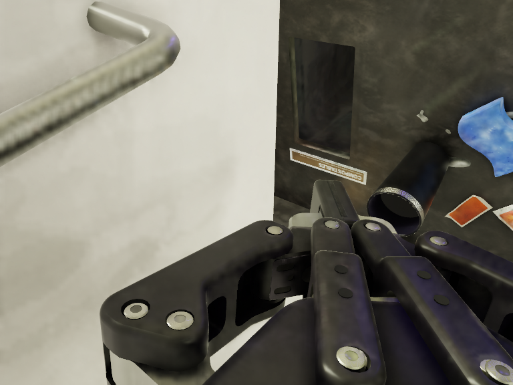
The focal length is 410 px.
> Compute the displacement from the fingertips to point (x=257, y=102) in the end-effector frame. (Unit: m) Answer in a sentence.
It's 0.028 m left, 0.031 m up and 0.050 m forward.
> Estimate how much forward motion is left before the fingertips come level with point (x=274, y=14). (Unit: m) Tell me briefly.
0.047 m along the approach axis.
> In this picture, point (x=269, y=168) is left of the gripper or right? Tell me briefly.
Hmm, left.
